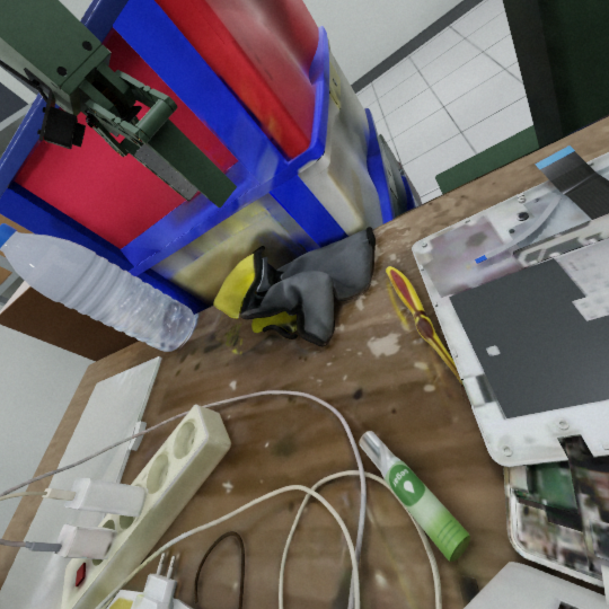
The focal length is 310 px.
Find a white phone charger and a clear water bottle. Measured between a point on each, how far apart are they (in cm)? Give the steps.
White phone charger: at (159, 592), depth ~ 28.5 cm
Clear water bottle: at (77, 284), depth ~ 43.8 cm
Offset across the image ~ 32.0 cm
Depth offset = 43.8 - 28.5 = 15.3 cm
Total distance = sqrt(offset across the image**2 + depth offset**2) = sqrt(32.0**2 + 15.3**2) = 35.5 cm
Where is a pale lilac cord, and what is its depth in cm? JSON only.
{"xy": [362, 490], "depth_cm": 23.2}
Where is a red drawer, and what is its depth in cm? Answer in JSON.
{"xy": [236, 11], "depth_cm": 33.0}
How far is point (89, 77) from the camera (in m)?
0.213
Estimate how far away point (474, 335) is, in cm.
23.3
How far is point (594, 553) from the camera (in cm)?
14.8
